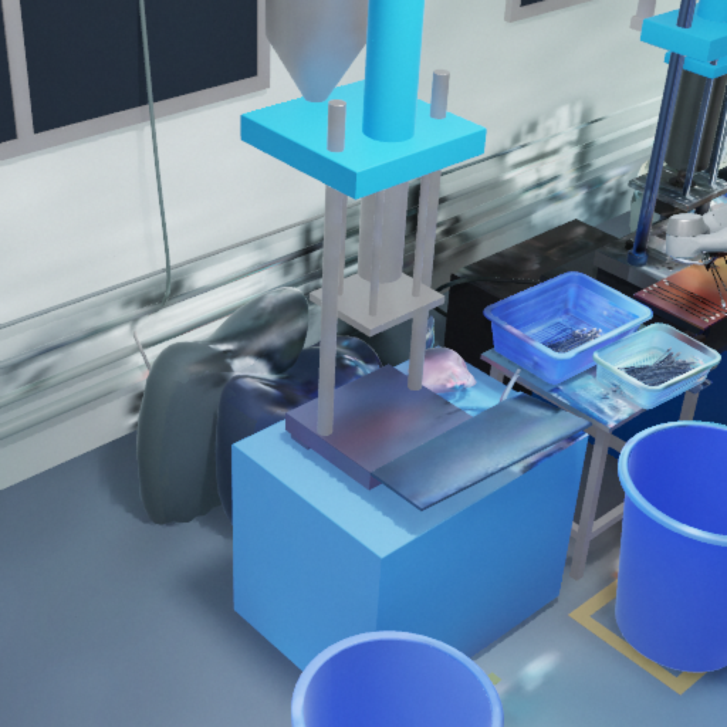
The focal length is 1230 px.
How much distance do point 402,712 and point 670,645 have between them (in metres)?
0.859

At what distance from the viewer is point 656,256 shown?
410.4 cm

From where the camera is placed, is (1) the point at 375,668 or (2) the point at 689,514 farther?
(2) the point at 689,514

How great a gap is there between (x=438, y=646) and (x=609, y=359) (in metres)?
1.169

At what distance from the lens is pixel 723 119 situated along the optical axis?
3.923 metres

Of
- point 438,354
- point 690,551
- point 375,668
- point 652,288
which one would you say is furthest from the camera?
point 652,288

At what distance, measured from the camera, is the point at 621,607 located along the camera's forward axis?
3.609m

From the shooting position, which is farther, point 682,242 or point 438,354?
point 438,354

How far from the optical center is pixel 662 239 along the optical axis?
4093mm

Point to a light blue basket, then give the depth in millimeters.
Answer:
[652, 341], 3814 millimeters

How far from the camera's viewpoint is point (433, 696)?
304.5 centimetres

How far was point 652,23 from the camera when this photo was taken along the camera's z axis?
3.669 metres

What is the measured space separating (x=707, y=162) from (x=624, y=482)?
1.231 m

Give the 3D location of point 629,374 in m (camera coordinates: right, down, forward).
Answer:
(0.798, 0.032, 3.677)

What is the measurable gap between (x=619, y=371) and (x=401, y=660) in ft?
3.638

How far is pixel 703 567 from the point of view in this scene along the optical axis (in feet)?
10.654

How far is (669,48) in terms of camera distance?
11.994ft

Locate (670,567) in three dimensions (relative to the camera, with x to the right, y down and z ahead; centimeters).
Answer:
(82.8, 54.9, 330.3)
